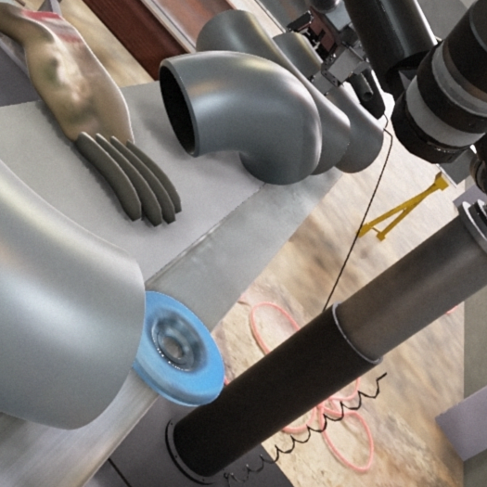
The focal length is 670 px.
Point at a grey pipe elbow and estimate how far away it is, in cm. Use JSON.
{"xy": [218, 94], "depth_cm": 70.8}
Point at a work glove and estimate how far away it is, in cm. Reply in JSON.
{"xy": [78, 75], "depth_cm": 65.6}
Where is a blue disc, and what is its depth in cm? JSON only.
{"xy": [201, 360], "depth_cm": 55.6}
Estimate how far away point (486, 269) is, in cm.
128.9
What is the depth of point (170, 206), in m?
0.644
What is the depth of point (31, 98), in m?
0.714
